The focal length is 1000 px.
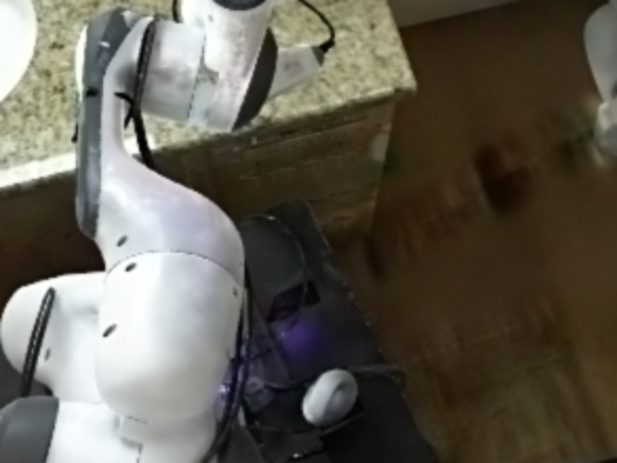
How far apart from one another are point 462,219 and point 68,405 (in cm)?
170.4

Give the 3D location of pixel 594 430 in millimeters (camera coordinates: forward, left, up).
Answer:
(2264, -651, -454)

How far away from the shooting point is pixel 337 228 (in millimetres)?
2182

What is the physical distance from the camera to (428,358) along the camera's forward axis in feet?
7.59

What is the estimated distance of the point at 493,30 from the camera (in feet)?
8.45

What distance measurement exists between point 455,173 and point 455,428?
61.1 cm

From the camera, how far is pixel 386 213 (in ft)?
7.93

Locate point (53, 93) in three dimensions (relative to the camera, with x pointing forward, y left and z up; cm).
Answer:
(152.1, 36.9, 20.4)

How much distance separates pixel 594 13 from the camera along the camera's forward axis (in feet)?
8.34

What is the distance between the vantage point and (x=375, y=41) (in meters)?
1.55

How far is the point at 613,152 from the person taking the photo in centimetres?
246.2

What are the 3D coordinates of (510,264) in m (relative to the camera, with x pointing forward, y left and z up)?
(2.382, -0.485, -0.080)

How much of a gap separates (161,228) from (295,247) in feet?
2.48

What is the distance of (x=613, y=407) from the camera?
2280 mm

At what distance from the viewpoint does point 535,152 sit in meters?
2.47

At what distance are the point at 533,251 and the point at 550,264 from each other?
0.165 feet
